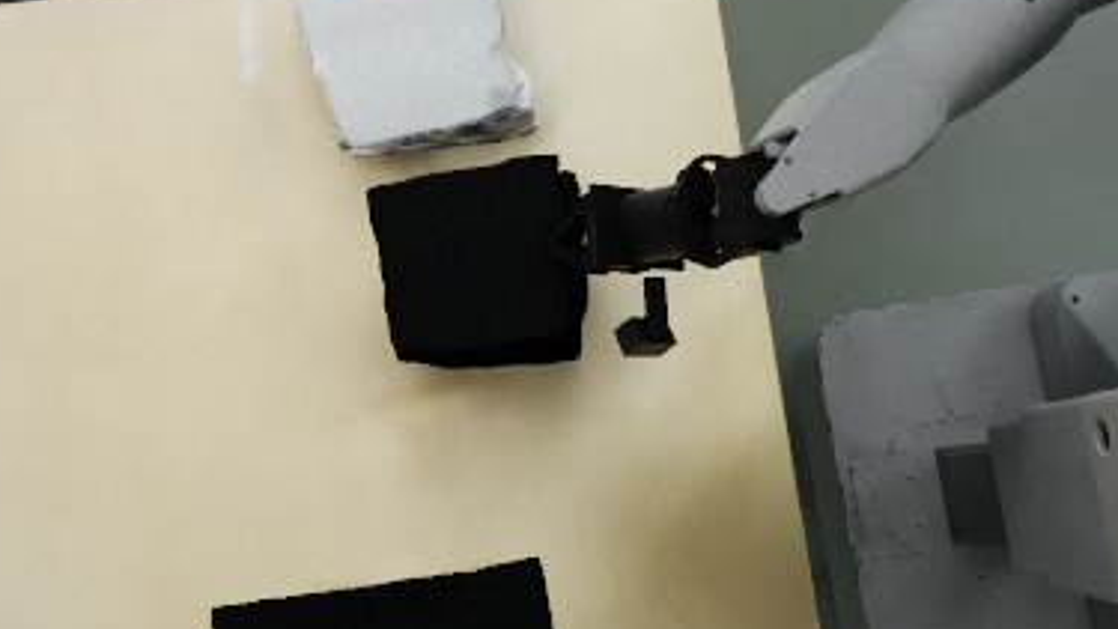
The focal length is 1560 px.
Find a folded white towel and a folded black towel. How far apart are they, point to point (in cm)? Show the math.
Folded white towel: pixel (386, 87), depth ≈ 143.0 cm
Folded black towel: pixel (502, 272), depth ≈ 132.7 cm
Gap across the image ≈ 20.4 cm
Depth gap = 143.0 - 132.7 = 10.3 cm
Straight-line distance = √(gap across the image² + depth gap²) = √(20.4² + 10.3²) = 22.9 cm
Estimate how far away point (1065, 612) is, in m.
1.939
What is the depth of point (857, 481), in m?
1.959
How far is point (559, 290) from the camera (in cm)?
133.0
